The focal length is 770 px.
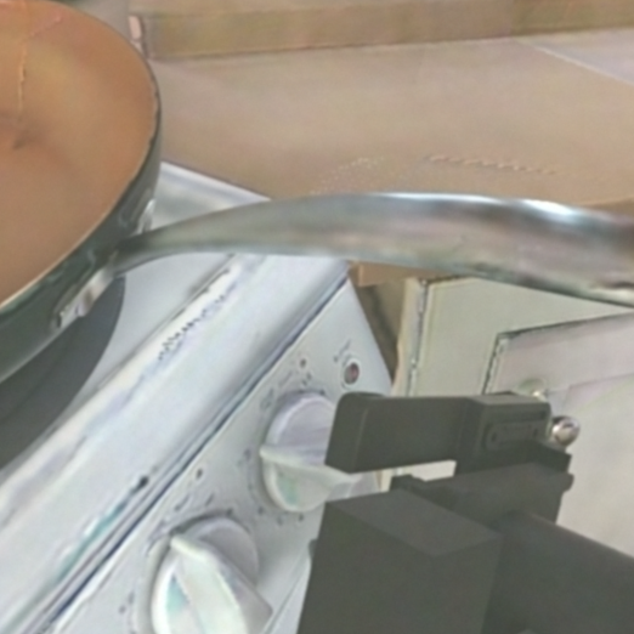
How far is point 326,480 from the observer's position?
33.5 centimetres

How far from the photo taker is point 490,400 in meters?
0.245

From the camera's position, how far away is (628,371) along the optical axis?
0.476 m

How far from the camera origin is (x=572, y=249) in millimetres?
180

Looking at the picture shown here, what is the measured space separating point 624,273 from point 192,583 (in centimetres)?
18.7

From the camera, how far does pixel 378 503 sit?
5.96 inches

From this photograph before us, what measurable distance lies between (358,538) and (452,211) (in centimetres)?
9.0

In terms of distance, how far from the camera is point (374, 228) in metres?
0.198

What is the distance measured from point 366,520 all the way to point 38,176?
27.4cm

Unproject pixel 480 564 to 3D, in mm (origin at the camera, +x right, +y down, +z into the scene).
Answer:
(30, 46, 143)

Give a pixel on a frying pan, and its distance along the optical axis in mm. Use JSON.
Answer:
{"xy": [12, 184], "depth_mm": 352}

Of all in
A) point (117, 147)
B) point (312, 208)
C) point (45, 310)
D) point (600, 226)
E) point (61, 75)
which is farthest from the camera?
point (61, 75)

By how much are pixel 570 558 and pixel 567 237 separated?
8.5cm

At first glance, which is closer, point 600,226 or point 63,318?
point 600,226

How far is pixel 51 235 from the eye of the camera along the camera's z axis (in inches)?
12.78

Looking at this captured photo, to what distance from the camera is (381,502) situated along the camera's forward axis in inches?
6.01

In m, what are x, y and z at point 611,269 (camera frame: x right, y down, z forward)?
(0.068, -0.011, 0.176)

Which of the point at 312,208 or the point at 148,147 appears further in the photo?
the point at 148,147
